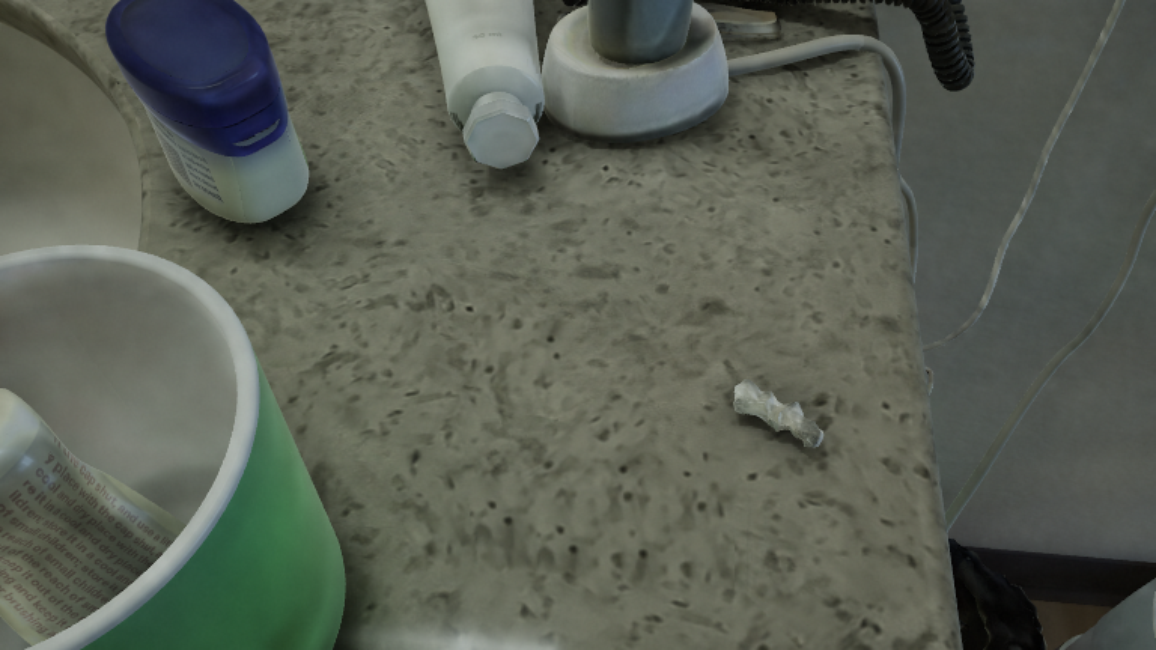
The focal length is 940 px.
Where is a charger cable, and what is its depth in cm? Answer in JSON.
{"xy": [852, 41], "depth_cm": 32.1}
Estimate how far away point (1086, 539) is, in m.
0.969
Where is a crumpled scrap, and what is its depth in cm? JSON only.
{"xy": [763, 402], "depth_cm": 23.5}
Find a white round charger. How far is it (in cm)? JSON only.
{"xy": [599, 103], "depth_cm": 28.7}
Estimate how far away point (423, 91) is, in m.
0.317
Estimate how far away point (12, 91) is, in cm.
43.7
